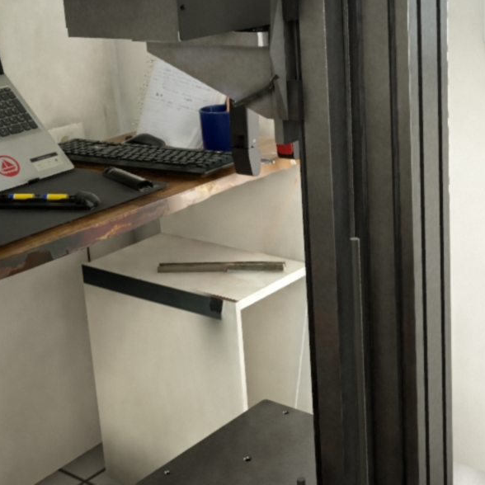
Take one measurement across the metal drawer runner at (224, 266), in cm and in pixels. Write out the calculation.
Actual size: about 26.1 cm
Endpoints: (157, 268), (286, 265)
Size in pixels = sqrt((286 - 157)^2 + (268 - 265)^2) = 129 px
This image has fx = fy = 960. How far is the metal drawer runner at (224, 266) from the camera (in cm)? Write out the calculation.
Distance from the camera = focal length * actual size / size in pixels = 960 * 26.1 / 129 = 194.2 cm
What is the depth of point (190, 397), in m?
1.907
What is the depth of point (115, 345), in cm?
201.8
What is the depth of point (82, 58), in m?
2.128
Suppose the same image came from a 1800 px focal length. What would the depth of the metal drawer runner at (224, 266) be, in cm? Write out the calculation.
Distance from the camera = focal length * actual size / size in pixels = 1800 * 26.1 / 129 = 364.2 cm
